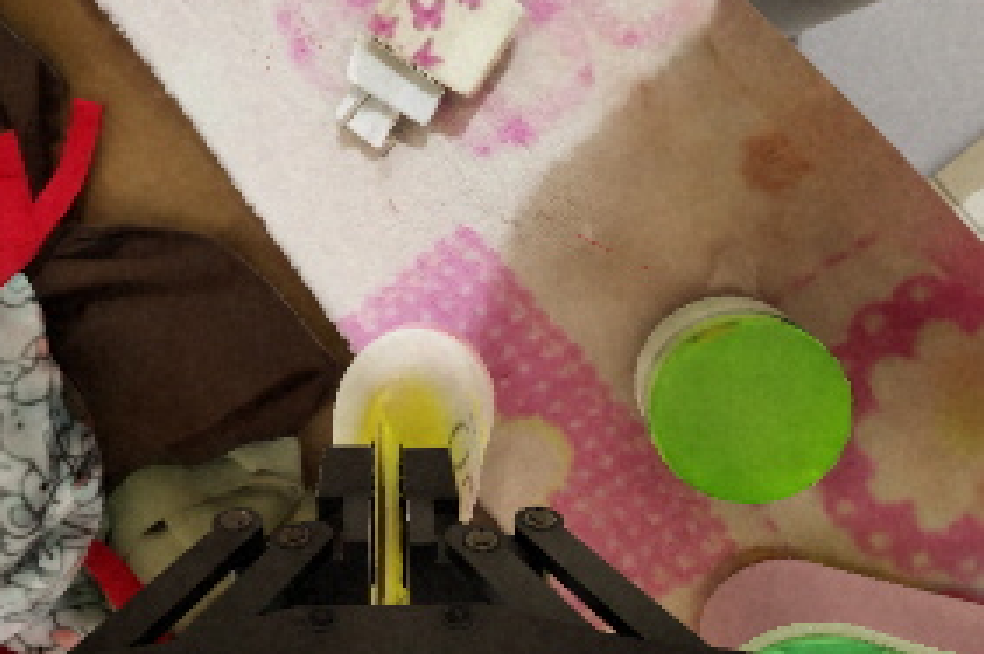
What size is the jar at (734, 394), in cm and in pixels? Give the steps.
Actual size ~ 7.5 cm
Opposite edges: (662, 322), (818, 478)
Size in pixels = sqrt((818 - 662)**2 + (478 - 322)**2) = 221 px
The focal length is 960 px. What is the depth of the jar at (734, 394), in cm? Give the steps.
Distance = focal length * actual size / size in pixels = 960 * 7.5 / 221 = 32.6 cm
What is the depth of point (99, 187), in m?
0.399
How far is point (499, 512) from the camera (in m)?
0.392
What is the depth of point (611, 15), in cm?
35.0
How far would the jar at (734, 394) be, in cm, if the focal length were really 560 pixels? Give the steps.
Distance = focal length * actual size / size in pixels = 560 * 7.5 / 221 = 19.0 cm
